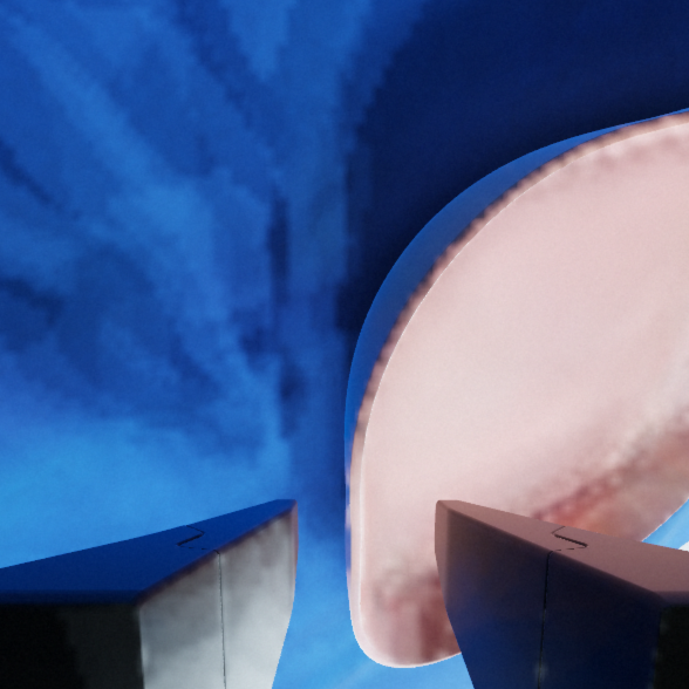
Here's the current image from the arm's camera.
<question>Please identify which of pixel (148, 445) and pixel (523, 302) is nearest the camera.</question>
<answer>pixel (148, 445)</answer>
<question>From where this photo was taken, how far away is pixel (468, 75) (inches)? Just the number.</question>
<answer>4.2</answer>
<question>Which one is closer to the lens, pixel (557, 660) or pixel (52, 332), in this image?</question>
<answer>pixel (557, 660)</answer>
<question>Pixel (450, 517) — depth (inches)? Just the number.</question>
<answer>4.3</answer>
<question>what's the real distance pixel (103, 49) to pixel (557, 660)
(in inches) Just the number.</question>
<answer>3.3</answer>
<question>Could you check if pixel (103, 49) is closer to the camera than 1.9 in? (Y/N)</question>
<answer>N</answer>
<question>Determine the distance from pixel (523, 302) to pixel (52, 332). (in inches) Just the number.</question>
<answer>3.7</answer>
